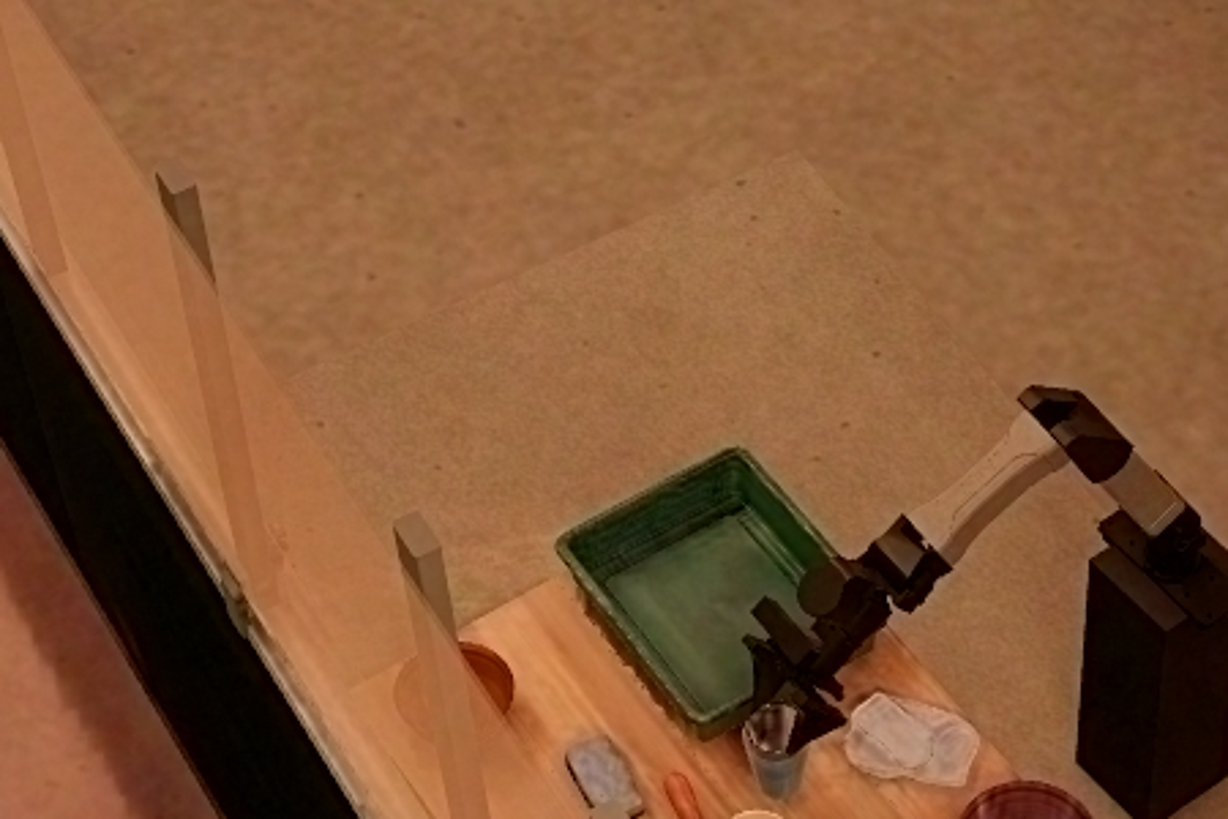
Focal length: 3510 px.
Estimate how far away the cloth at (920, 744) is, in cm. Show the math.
Real size ≈ 14.8 cm
Edge pixels: (852, 728), (973, 758)
Size in pixels = √((973 − 852)² + (758 − 728)²) = 125 px
Distance = focal length × real size ÷ size in pixels = 3510 × 14.8 ÷ 125 = 415.6 cm
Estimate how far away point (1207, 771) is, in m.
4.530
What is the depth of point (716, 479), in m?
4.324
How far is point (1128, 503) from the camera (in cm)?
404.7
